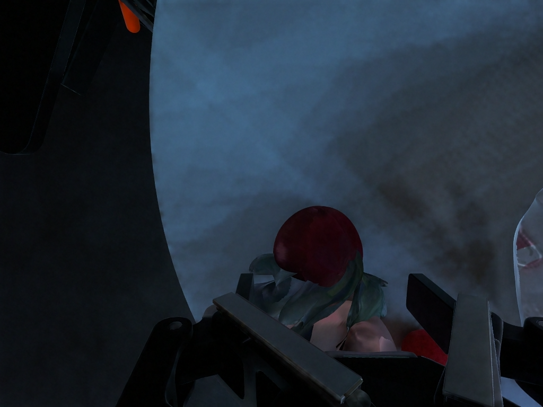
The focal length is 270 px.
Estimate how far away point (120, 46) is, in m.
0.918
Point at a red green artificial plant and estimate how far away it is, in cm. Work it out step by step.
Pixel: (305, 294)
Edge pixels: (288, 324), (360, 238)
Apparent span = √((360 − 288)² + (324 − 238)²) = 112 px
Actual span ≈ 8.7 cm
Distance = focal length × actual span / apparent span = 270 × 8.7 / 112 = 21.0 cm
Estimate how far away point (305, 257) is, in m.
0.200
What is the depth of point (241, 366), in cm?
10.7
